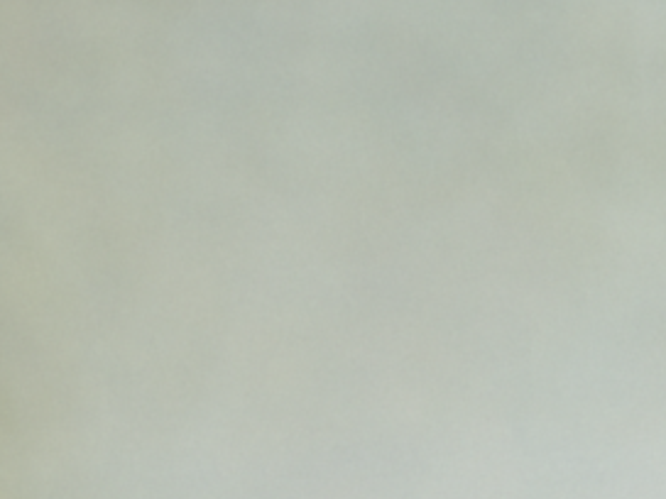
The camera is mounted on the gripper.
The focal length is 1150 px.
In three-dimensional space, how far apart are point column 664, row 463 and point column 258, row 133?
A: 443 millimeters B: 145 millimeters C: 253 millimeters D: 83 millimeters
D: 83 millimeters

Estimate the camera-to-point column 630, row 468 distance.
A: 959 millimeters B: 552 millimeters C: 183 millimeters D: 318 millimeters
C: 183 millimeters

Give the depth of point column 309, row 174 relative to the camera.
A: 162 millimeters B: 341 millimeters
A: 162 millimeters

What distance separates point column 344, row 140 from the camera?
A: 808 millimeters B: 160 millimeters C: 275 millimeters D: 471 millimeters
B: 160 millimeters

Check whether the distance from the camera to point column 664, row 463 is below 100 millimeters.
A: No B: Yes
A: No

